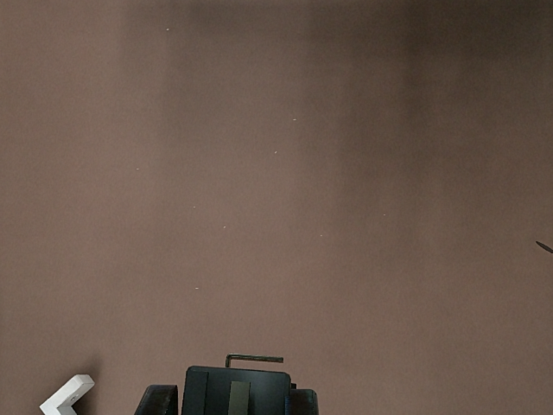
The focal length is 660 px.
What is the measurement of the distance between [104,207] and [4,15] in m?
0.163

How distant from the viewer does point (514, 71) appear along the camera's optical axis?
441 millimetres

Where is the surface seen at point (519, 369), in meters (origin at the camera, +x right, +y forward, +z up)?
(0.145, 0.395, -0.096)

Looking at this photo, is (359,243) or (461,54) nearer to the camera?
(359,243)

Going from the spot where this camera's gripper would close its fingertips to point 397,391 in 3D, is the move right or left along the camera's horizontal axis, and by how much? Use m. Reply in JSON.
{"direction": "right", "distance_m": 0.081}

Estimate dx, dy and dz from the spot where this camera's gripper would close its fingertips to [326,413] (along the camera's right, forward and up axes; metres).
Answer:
(0.039, 0.237, -0.069)

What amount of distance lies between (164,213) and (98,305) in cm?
7.1

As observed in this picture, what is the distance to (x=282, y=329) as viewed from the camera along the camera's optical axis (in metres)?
0.408

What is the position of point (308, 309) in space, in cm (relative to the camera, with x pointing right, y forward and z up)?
(1.9, 41.0, -6.3)

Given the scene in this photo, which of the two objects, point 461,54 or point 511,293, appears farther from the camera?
point 461,54

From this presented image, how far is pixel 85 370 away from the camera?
1.338 ft

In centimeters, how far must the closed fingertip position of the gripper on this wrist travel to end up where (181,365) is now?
25.6

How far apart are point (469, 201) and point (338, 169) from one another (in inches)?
3.37

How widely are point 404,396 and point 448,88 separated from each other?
200 millimetres

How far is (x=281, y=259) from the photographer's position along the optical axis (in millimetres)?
418

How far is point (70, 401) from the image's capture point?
392 mm

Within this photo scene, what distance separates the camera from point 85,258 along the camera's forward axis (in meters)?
0.425

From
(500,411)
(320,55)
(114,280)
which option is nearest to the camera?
(500,411)

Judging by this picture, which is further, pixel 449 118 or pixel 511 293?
pixel 449 118

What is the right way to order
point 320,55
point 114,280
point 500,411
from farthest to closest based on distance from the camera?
1. point 320,55
2. point 114,280
3. point 500,411

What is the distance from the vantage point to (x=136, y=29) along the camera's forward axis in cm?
46.3

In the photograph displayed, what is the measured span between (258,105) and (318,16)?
7.7 cm

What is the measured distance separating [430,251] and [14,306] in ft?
0.868

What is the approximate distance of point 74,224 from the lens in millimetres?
431

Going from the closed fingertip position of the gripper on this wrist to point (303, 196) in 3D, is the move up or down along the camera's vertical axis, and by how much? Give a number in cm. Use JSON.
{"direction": "up", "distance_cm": 6.0}

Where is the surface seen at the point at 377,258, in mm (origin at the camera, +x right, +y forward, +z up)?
(63, 416, -32)

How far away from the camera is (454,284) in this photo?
1.343 ft
